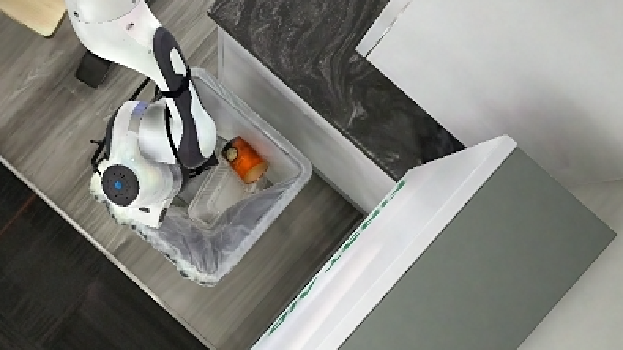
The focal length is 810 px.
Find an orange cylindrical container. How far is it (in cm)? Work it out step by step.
Location: (243, 161)
Endpoints: (228, 141), (259, 178)
Span in the image = sqrt((259 - 228)^2 + (178 - 141)^2) = 48 px
Actual span ≈ 12.6 cm
Distance from the camera = focal length * actual span / span in the image = 810 * 12.6 / 48 = 212.6 cm
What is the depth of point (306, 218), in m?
2.515
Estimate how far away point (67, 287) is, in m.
2.508
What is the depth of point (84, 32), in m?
1.160
